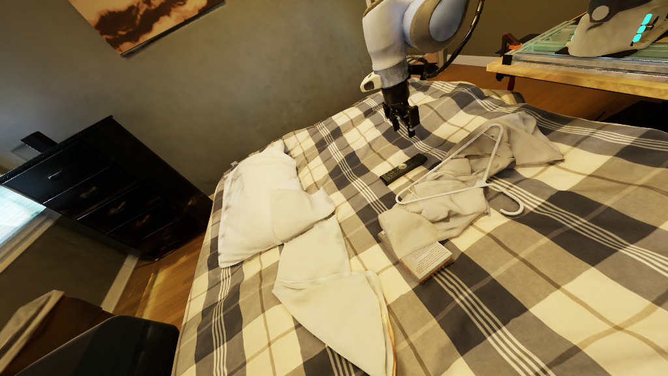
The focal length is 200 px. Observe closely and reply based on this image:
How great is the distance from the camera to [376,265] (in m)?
0.573

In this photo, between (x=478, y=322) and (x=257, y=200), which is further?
(x=257, y=200)

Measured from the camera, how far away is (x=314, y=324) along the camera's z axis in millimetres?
496

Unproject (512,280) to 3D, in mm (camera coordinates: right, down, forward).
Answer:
(388, 201, 441)

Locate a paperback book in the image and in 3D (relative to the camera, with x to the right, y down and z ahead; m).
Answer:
[434,258], at (0.252, 0.176, 0.508)

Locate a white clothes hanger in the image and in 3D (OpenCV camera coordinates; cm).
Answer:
(480, 182), at (42.6, -1.6, 58.9)

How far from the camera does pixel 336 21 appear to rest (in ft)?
6.543

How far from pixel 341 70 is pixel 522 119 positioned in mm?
2003

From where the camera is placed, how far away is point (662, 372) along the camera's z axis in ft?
0.971

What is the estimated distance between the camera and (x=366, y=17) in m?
0.464

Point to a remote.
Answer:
(419, 161)

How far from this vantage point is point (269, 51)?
1929mm

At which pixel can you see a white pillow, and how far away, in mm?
(249, 232), 741 mm

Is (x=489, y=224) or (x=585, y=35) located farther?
(x=585, y=35)

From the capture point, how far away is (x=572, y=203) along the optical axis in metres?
0.489

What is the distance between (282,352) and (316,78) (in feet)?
7.669

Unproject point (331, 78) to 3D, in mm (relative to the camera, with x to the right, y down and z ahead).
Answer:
(-33, -1222, 2255)

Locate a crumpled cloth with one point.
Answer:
[399, 229]

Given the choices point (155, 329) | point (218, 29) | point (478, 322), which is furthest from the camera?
point (218, 29)

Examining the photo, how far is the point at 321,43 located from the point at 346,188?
190.2 cm

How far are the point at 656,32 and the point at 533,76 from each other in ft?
0.812

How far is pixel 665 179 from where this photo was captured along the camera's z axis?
17.22 inches
